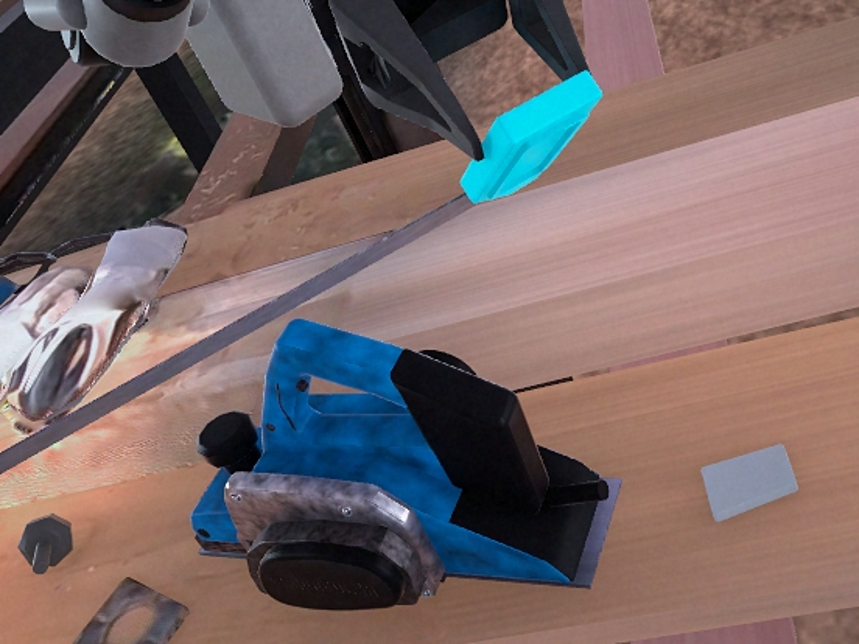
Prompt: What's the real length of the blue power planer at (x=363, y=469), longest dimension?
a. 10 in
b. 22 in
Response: a

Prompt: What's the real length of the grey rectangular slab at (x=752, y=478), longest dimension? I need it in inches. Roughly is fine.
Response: 2 in

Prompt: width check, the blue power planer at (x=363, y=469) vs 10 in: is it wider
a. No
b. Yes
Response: a

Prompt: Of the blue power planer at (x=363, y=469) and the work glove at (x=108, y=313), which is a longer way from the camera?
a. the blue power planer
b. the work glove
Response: b

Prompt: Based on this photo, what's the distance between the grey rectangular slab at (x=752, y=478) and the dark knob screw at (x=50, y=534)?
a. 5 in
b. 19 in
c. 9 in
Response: b

